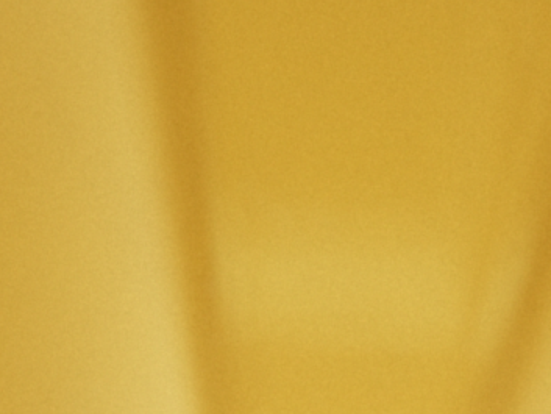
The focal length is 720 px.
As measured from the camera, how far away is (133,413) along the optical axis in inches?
4.34

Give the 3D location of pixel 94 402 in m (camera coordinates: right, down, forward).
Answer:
(-0.023, 0.025, 0.092)

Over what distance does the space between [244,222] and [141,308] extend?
0.030 m

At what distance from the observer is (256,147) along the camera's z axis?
0.417 ft

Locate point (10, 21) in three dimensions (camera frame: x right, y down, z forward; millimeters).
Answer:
(-23, -16, 67)

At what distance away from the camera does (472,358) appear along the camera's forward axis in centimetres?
15.2

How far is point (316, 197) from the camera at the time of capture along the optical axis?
132 millimetres

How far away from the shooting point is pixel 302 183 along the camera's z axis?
0.428ft

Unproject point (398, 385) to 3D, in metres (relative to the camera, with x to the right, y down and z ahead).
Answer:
(0.028, 0.040, 0.160)

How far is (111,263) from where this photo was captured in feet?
0.322

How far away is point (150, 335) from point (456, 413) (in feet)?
0.267

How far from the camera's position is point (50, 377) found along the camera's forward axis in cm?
7.8

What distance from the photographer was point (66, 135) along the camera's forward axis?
3.21 inches

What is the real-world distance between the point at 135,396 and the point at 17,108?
0.056 m

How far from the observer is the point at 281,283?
0.145m
